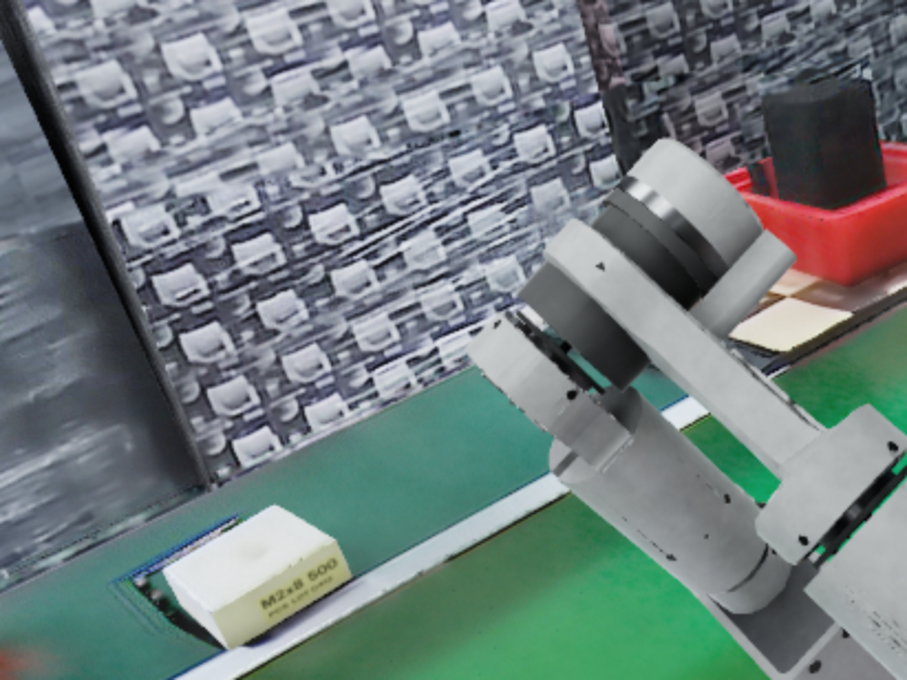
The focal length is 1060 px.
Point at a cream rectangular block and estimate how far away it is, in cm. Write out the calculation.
Location: (263, 553)
Opposite edges: (190, 613), (326, 534)
Size in the image = sqrt((326 - 190)**2 + (613 - 534)**2) = 157 px
Physical size ~ 13.9 cm
Depth = focal length * physical size / size in the image = 1060 * 13.9 / 157 = 93.8 cm
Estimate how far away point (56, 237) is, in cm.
200.6
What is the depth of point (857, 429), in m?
0.294
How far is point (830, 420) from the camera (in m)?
0.979
